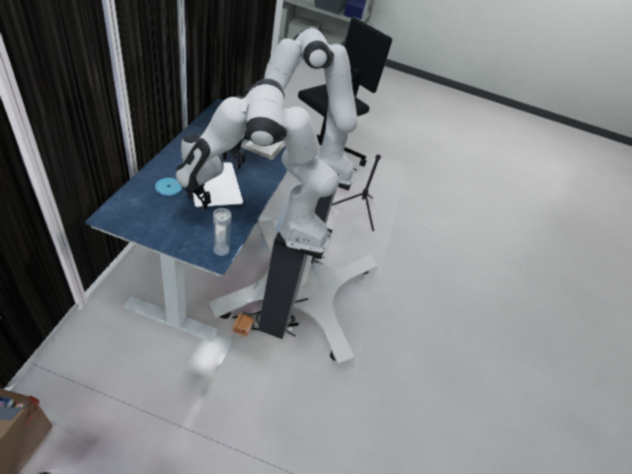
- camera range to the spot at 324,88: 3.31m
- depth reading for the spot at 361,160: 3.47m
- the clear cylinder at 221,227 vs the blue round disc at 163,187 closest: the clear cylinder
- distance between the blue round disc at 163,187 and the clear cylinder at 221,227: 0.48m
- excess range of the spot at 258,150 relative to the spot at 19,462: 0.56m
